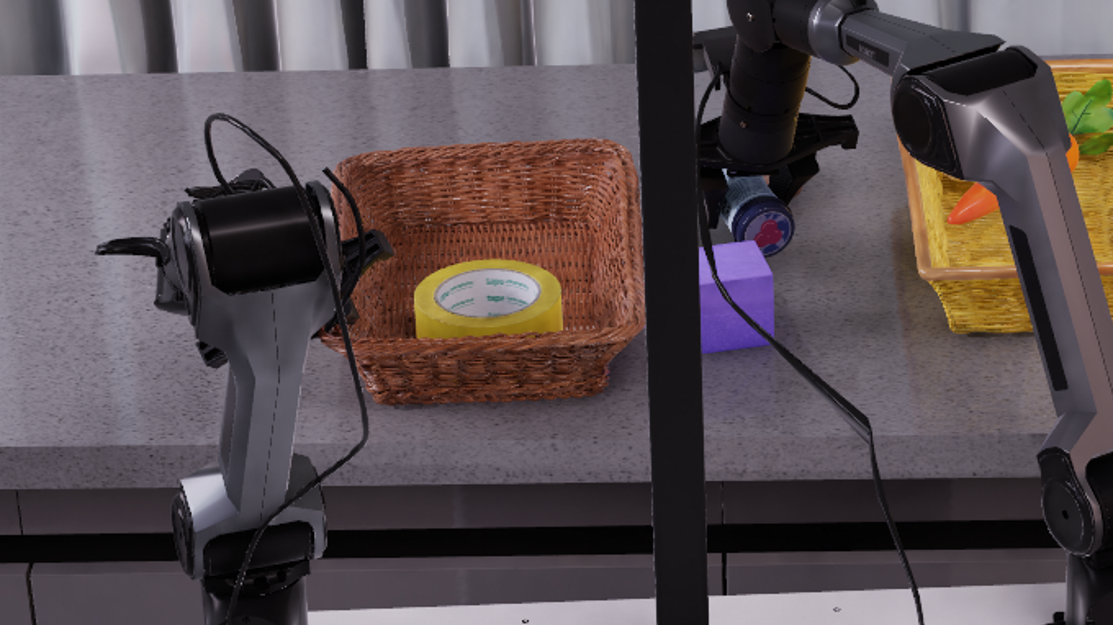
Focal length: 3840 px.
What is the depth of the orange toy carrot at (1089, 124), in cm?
315.2
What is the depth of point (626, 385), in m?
2.85
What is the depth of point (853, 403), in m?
2.81
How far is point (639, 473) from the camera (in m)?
2.79
